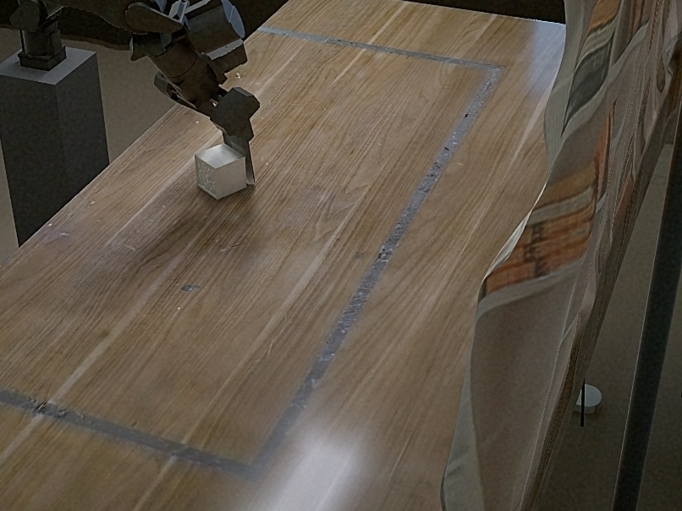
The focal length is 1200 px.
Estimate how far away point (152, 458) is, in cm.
130.2
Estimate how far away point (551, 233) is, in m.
0.93
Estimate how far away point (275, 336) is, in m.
1.47
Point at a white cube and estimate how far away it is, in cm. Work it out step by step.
Pixel: (216, 163)
Opposite edges: (211, 148), (230, 193)
Apparent size = √((230 - 211)² + (193 - 148)²) = 49 px
True size ≈ 7.3 cm
Distance from the camera = focal length · true size / apparent size = 1200 · 7.3 / 49 = 178.8 cm
